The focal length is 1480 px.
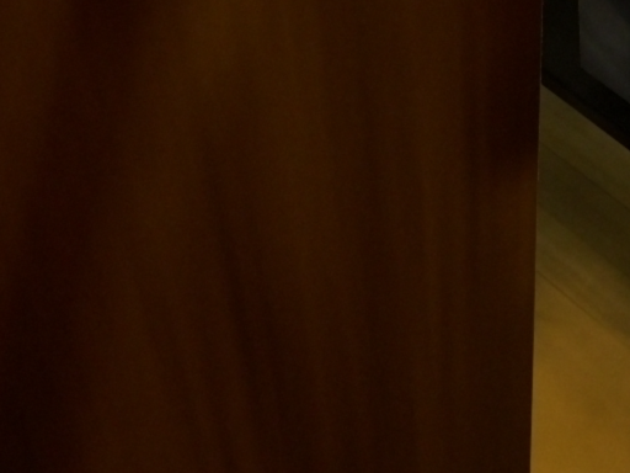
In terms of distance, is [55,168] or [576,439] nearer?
[55,168]

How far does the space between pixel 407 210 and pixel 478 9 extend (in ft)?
0.24

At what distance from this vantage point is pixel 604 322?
4.108 ft

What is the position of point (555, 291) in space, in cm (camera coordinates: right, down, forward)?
(21.0, 4.8, 128.1)

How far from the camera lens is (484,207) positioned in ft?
1.70

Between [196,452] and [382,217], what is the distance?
0.10 meters

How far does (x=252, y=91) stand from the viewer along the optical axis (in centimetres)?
41.3

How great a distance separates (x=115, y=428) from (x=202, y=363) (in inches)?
1.30

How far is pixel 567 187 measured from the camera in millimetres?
1365

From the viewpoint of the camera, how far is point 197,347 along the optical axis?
0.46 metres

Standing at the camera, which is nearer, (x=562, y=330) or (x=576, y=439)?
(x=576, y=439)

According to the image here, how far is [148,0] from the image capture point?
1.218 feet

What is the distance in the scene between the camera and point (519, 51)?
0.48 meters

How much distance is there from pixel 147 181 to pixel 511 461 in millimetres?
292

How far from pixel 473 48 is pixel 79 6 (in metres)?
0.15

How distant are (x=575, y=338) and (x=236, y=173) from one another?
85.8 centimetres

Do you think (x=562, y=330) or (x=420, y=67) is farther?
(x=562, y=330)

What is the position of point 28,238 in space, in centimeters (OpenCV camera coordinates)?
(-7.5, 0.0, 39.2)

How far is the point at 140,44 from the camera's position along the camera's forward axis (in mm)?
378

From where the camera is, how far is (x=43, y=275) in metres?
0.40

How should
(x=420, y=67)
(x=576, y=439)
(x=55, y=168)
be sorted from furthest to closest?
(x=576, y=439), (x=420, y=67), (x=55, y=168)

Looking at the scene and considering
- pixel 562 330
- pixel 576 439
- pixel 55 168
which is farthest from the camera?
pixel 562 330

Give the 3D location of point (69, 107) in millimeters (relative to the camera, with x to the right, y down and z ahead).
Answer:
(-62, -32, 375)
